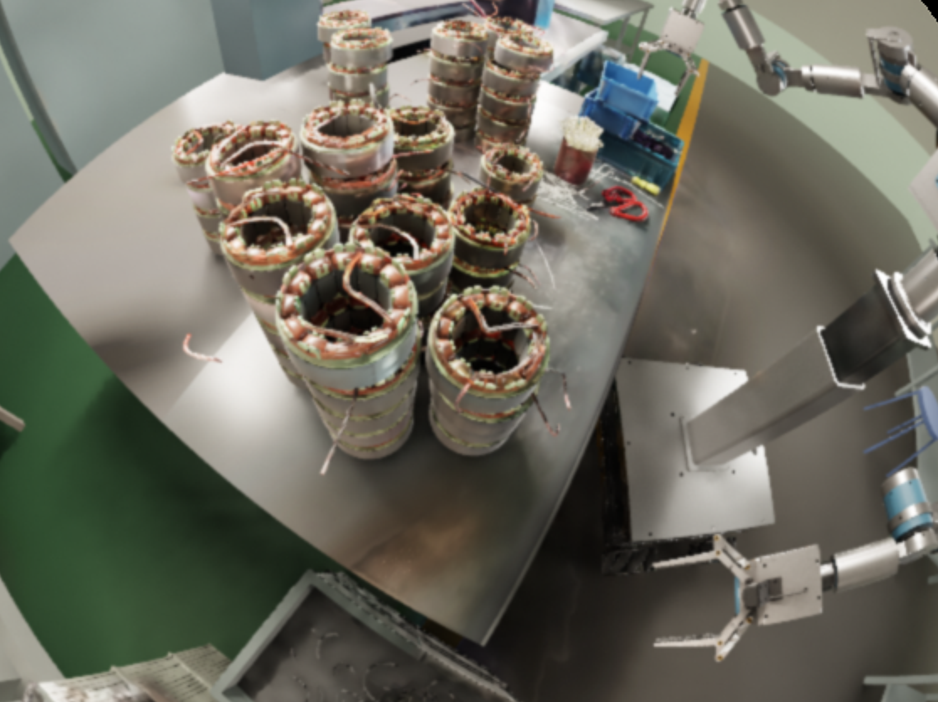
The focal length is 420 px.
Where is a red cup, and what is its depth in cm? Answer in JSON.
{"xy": [574, 158], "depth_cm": 80.9}
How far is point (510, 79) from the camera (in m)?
0.691
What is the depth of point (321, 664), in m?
0.743
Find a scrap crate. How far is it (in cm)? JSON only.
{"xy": [350, 652], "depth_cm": 76.0}
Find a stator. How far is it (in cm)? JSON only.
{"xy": [484, 311], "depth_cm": 42.5}
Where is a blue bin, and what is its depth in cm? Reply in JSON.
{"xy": [612, 89], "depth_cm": 74.9}
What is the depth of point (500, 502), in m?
0.545
